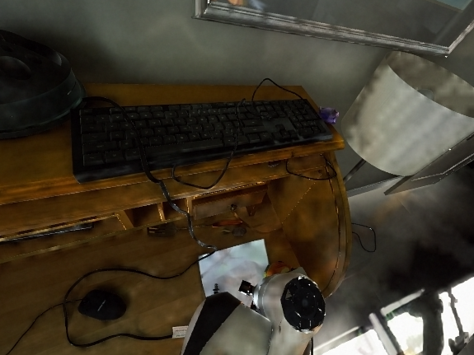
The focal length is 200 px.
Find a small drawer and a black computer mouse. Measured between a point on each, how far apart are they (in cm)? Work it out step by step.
Small drawer: pixel (213, 201), depth ~ 51.8 cm
Black computer mouse: pixel (109, 305), depth ~ 51.2 cm
Offset across the image ~ 36.9 cm
Depth offset = 51.8 - 51.2 = 0.6 cm
Total distance = sqrt(offset across the image**2 + depth offset**2) = sqrt(36.9**2 + 0.6**2) = 36.9 cm
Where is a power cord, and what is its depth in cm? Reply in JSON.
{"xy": [177, 333], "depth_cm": 52.3}
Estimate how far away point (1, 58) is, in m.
0.255
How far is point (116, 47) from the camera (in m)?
0.390
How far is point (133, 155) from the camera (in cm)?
29.0
